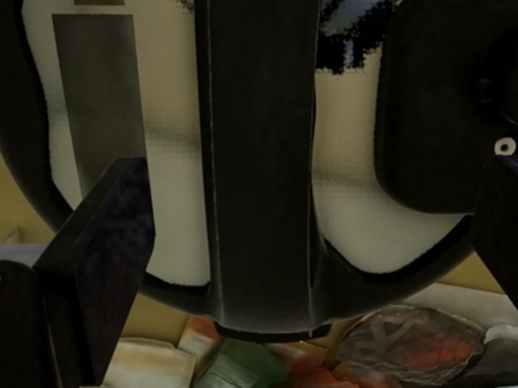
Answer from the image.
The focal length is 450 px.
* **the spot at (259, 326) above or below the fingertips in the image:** Below.
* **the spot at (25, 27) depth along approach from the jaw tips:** 9.3 centimeters.
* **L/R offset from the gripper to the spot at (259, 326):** Left 1.3 centimeters.
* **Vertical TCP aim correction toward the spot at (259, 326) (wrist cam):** Down.
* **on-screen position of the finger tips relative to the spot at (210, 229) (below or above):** Above.
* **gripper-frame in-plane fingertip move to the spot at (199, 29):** Left 3.5 centimeters, up 2.3 centimeters.
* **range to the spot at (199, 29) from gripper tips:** 9.2 centimeters.
